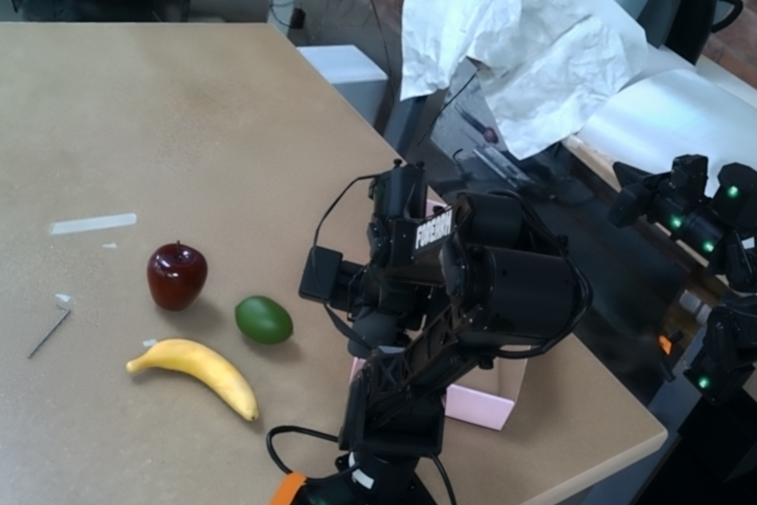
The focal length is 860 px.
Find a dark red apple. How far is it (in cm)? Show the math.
Position in the image: (179, 271)
Edge pixels: (158, 305), (190, 247)
Size in the image = sqrt((190 - 158)^2 + (305 - 247)^2) = 66 px
Real size ≈ 8.4 cm
Depth = focal length * real size / size in the image = 860 * 8.4 / 66 = 109.5 cm
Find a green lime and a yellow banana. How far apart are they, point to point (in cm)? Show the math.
Green lime: at (264, 316), depth ≈ 106.9 cm
Yellow banana: at (194, 365), depth ≈ 101.3 cm
Offset across the image ≈ 9.0 cm
Depth offset = 106.9 - 101.3 = 5.6 cm
Straight-line distance = sqrt(offset across the image^2 + depth offset^2) = sqrt(9.0^2 + 5.6^2) = 10.6 cm
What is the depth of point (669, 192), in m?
1.191
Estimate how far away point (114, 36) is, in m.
1.633
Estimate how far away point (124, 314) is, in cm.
107.7
